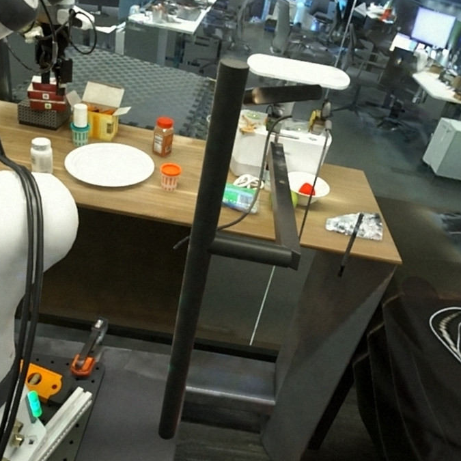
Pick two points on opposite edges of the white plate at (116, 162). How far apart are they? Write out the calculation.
Real span ≈ 21.7 cm
Edges: (64, 164), (153, 164)
Span in pixels = 153 - 64 = 89 px
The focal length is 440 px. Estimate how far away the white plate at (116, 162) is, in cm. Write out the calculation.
Distance = focal length · real span / span in pixels = 440 · 21.7 / 89 = 107.3 cm
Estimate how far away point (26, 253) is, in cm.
42.5
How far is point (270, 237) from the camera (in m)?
1.01
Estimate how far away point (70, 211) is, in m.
0.46
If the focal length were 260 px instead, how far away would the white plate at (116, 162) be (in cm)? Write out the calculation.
Distance = focal length · real span / span in pixels = 260 · 21.7 / 89 = 63.4 cm
